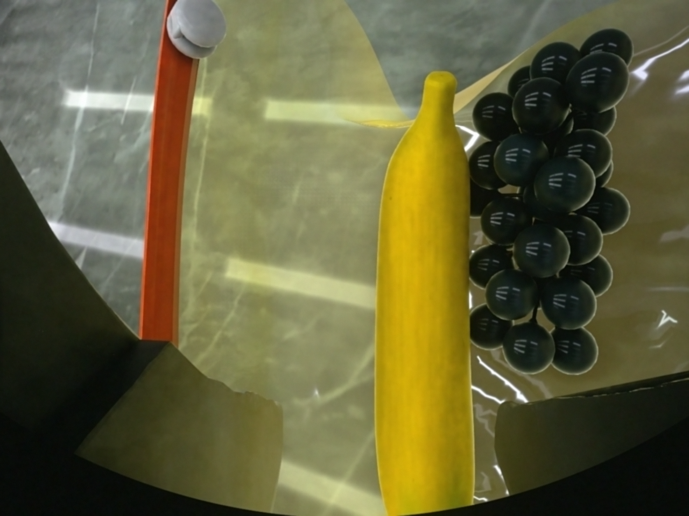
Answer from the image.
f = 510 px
pixel column 74, row 39 depth estimate ... 36.4 cm.
camera proximity pixel column 572, row 102 vs pixel column 463, row 244 ... Pixel column 572, row 102.
the dark grapes at pixel column 572, row 138 camera range ... 18.0 cm.
